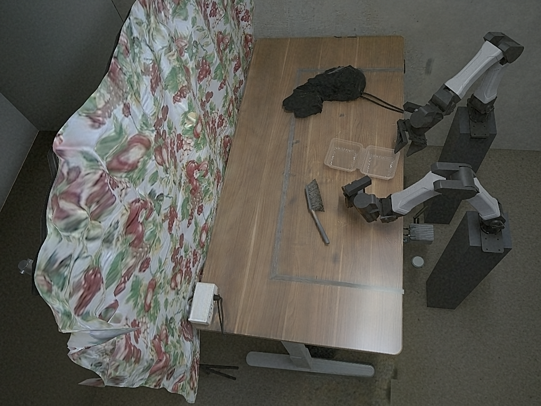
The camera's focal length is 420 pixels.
[request] How far off is the clear clamshell container at <375, 166> from whoever took this picture?
[reply] 1.71 m
[request] Give me the range from the camera to the grey brush at <316, 200>.
[reply] 1.65 m
[request] How far apart are the white power strip box at <201, 313> and the crumpled black cloth at <344, 83> in real space, point to point?
[reply] 1.15 m
